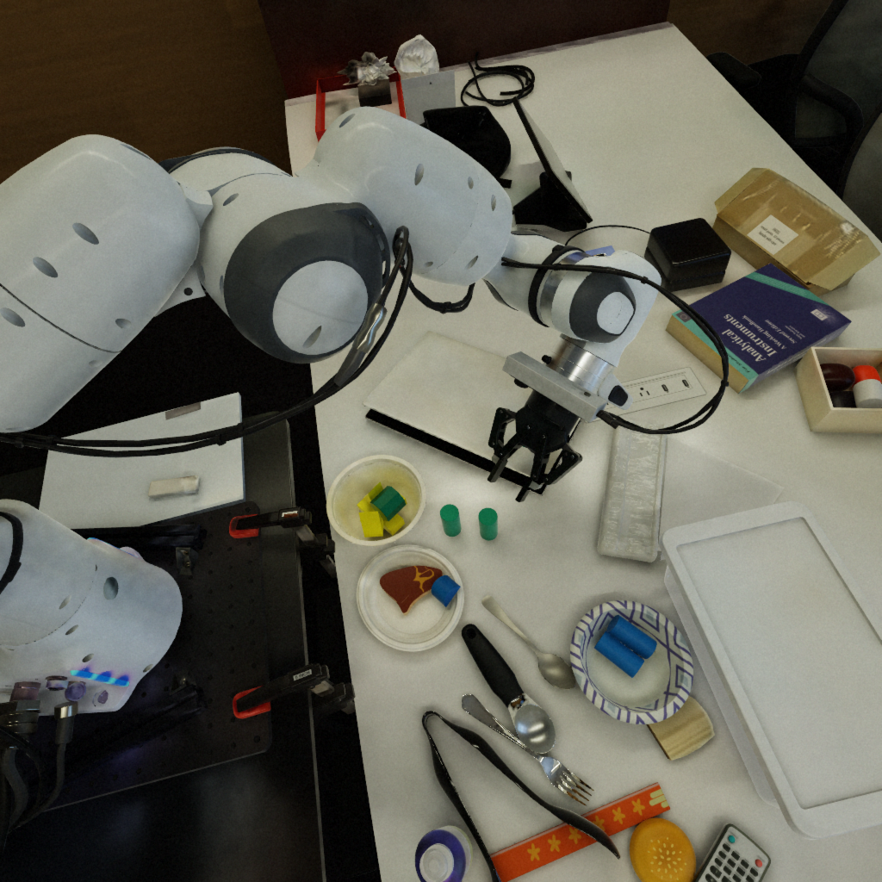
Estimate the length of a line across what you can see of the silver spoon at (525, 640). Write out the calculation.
Actual span ≈ 16.7 cm
Opposite edges: (483, 598), (573, 688)
Apparent span = √((573 - 483)² + (688 - 598)²) = 127 px
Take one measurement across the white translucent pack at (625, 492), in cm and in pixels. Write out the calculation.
Actual span ≈ 8.2 cm
Opposite edges: (604, 490), (660, 497)
Apparent span = √((660 - 604)² + (497 - 490)²) = 56 px
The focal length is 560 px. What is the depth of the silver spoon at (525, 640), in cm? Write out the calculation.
Distance from the camera = focal length × actual span / apparent span = 560 × 16.7 / 127 = 73.6 cm
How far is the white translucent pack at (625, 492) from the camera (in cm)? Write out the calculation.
Distance from the camera = focal length × actual span / apparent span = 560 × 8.2 / 56 = 82.0 cm
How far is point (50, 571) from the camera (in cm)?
47.1
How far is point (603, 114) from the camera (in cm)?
148.4
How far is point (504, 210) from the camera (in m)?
0.48
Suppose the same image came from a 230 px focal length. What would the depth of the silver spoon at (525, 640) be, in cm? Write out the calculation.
Distance from the camera = focal length × actual span / apparent span = 230 × 16.7 / 127 = 30.2 cm
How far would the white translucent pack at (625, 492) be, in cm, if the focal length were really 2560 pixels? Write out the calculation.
Distance from the camera = focal length × actual span / apparent span = 2560 × 8.2 / 56 = 374.9 cm
